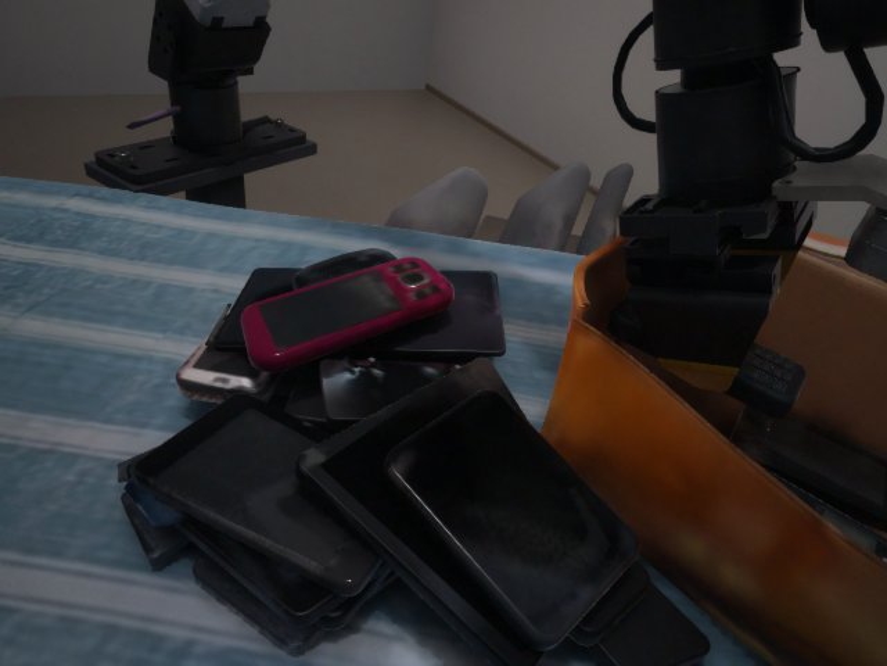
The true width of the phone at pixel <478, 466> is 0.092 m.
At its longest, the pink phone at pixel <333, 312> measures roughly 0.112 m.
